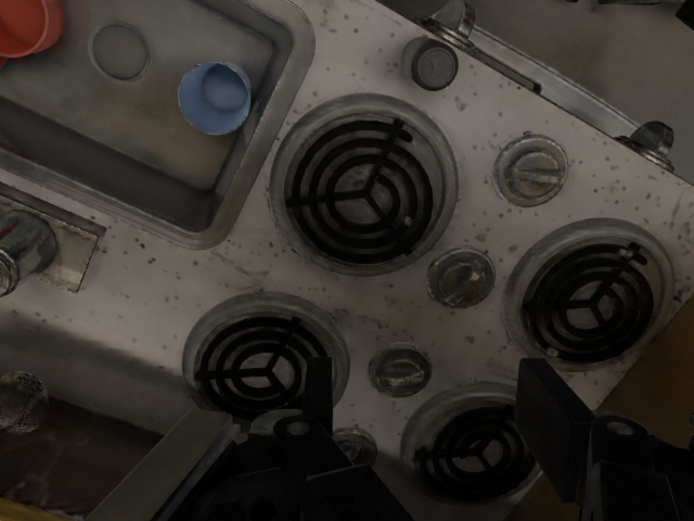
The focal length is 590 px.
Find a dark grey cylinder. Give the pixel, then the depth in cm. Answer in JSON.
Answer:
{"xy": [429, 59], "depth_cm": 33.8}

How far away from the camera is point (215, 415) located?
11.7 cm

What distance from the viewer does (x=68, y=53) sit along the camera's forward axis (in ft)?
1.434

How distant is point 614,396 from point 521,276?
155mm

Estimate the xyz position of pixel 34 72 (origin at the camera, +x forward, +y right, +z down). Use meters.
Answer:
(0.441, -0.235, -0.141)

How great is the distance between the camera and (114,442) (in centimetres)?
47.5

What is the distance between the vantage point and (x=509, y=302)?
459mm

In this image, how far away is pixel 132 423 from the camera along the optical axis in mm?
501

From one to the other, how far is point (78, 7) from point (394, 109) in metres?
0.242

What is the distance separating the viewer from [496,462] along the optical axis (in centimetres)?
52.9

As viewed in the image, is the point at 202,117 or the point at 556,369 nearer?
the point at 202,117

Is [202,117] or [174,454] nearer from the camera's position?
[174,454]

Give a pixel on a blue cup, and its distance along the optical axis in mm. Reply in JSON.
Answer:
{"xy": [214, 94], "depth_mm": 453}

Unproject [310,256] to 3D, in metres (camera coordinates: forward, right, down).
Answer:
(0.431, -0.027, -0.003)

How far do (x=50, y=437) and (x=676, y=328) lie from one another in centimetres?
50.1

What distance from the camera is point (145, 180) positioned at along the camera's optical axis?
1.492 feet

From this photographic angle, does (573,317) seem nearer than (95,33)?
No

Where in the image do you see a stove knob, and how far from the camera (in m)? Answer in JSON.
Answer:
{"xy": [458, 287], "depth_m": 0.443}

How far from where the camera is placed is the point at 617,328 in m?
0.472

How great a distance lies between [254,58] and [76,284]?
21.3 centimetres
